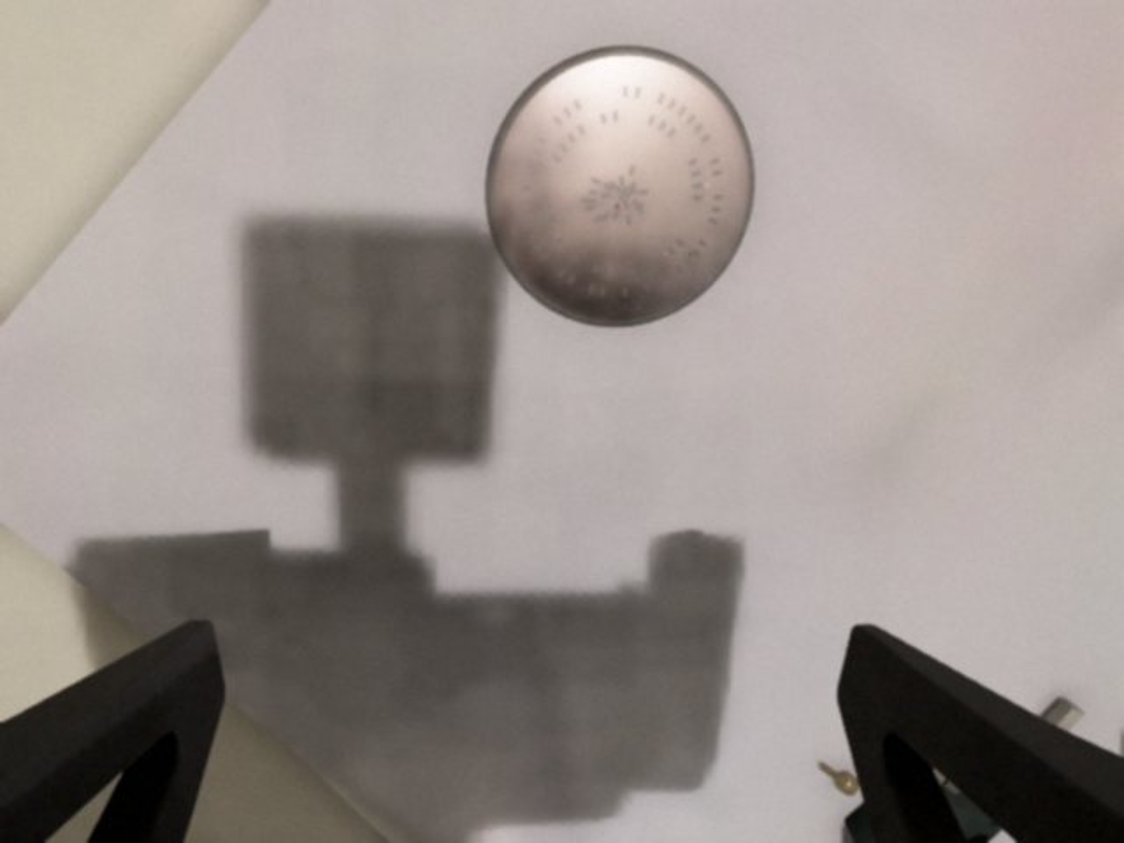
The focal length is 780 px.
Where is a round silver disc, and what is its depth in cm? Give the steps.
Position in the image: (626, 187)
Edges: (619, 45), (619, 326)
Span in pixels = 326 - 45 = 281 px
Real span ≈ 5.1 cm
Depth = focal length · real span / span in pixels = 780 · 5.1 / 281 = 14.2 cm
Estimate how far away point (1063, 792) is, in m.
0.07
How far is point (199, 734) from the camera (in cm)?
10.4
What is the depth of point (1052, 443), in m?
0.18
